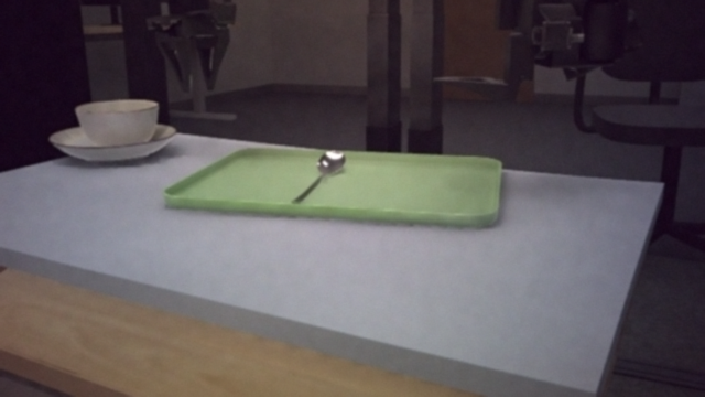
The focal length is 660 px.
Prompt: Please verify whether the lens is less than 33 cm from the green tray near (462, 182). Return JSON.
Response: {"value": false}

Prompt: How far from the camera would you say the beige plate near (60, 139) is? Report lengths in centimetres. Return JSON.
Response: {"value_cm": 98.4}

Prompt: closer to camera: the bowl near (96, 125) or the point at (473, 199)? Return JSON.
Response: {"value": "point at (473, 199)"}

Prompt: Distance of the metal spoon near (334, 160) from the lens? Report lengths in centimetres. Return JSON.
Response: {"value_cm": 89.4}

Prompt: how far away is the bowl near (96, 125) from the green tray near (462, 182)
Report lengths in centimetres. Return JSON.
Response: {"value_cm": 51.8}

